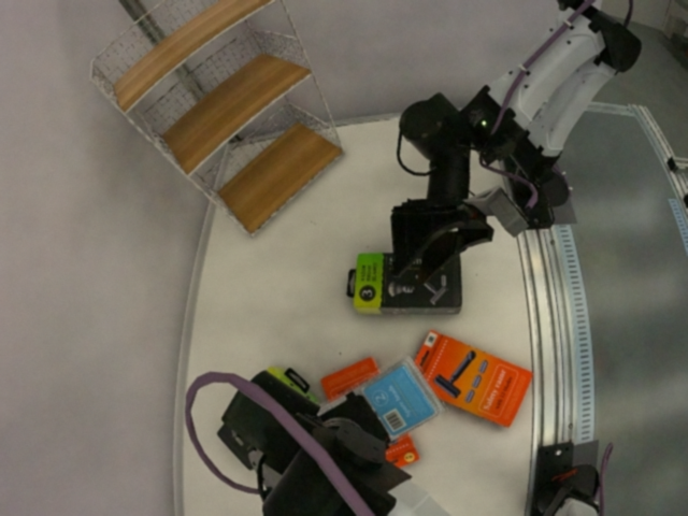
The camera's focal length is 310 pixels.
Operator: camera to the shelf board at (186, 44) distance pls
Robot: Approx. 345 millimetres.
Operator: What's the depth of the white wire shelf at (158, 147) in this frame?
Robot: Approx. 404 millimetres.
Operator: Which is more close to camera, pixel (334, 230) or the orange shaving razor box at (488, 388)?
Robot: The orange shaving razor box at (488, 388).
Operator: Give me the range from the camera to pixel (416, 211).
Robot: Approx. 360 millimetres.
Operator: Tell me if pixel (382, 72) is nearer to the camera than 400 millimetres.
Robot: No.
